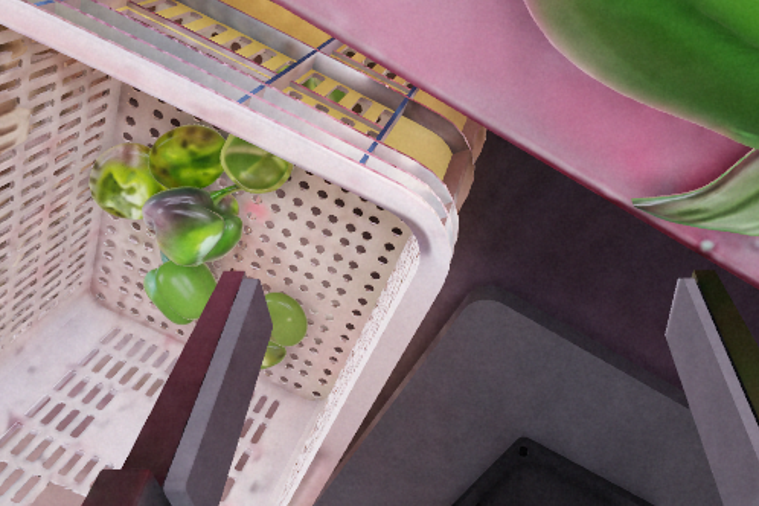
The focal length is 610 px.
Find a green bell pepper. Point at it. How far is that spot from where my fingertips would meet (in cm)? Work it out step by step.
Where the fingertips would meet: pixel (468, 302), depth ≈ 12.1 cm
Green bell pepper: pixel (168, 217), depth ≈ 58.2 cm
Forward = object depth − fingertip depth = 58.2 − 12.1 = 46.1 cm
Right of the fingertips ≈ -27.6 cm
Down from the fingertips ≈ -2.8 cm
Straight-line distance = √(forward² + right² + down²) = √(46.1² + (-27.6)² + (-2.8)²) = 53.8 cm
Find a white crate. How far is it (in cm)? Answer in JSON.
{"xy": [12, 363], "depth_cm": 64.7}
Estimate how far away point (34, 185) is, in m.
0.563
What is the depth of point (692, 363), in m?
0.110
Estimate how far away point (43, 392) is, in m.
0.649
